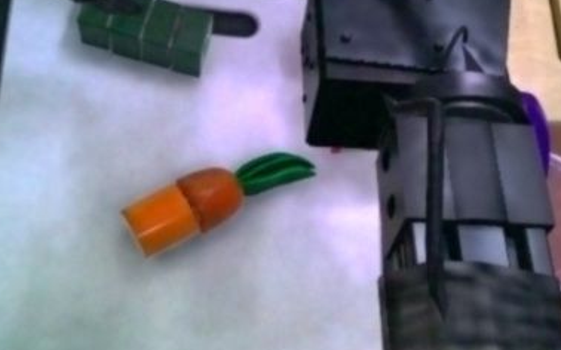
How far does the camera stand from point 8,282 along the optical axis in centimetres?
58.4

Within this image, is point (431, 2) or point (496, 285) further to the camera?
point (431, 2)

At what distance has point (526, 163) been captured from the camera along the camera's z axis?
0.784 ft

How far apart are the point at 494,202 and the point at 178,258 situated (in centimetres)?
39.9

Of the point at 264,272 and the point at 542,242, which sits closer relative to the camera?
the point at 542,242

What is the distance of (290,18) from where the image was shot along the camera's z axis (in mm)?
678

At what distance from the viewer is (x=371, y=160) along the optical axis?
25.46 inches

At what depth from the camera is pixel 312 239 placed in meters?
0.620

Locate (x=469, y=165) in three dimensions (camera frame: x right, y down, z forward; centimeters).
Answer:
(5.3, -0.3, 23.4)

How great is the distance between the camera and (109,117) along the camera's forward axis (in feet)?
2.068

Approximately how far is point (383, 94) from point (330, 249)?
38.2 centimetres

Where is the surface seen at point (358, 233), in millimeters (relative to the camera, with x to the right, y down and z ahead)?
(58, 43, 626)

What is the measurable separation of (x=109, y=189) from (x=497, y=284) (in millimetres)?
439

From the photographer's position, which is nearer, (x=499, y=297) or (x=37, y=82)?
(x=499, y=297)

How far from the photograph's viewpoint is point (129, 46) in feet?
2.061

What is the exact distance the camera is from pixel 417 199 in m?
0.227

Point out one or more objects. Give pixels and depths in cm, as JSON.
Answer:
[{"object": "green block", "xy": [165, 34], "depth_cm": 61.7}, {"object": "orange toy carrot", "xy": [223, 186], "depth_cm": 58.3}]

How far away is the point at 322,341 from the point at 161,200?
0.149 meters
